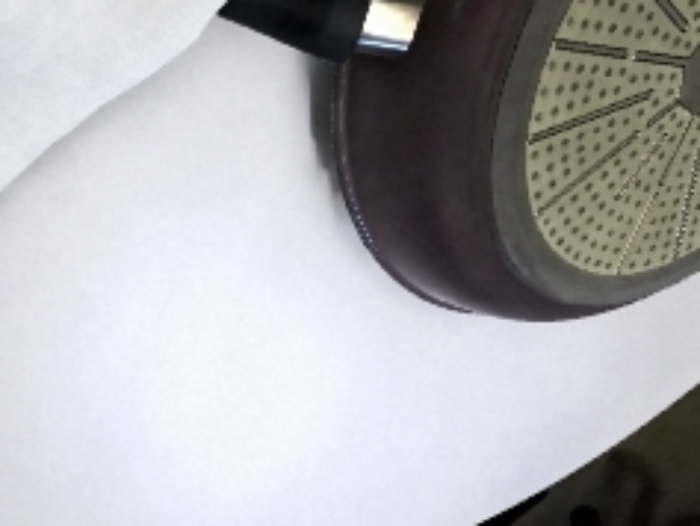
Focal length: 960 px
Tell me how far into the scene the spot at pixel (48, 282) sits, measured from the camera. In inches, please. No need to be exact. 16
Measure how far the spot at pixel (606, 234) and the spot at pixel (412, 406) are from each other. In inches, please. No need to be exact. 6
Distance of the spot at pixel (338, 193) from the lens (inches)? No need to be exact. 18
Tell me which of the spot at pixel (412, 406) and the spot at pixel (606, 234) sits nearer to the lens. spot at pixel (606, 234)
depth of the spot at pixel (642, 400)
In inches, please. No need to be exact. 27
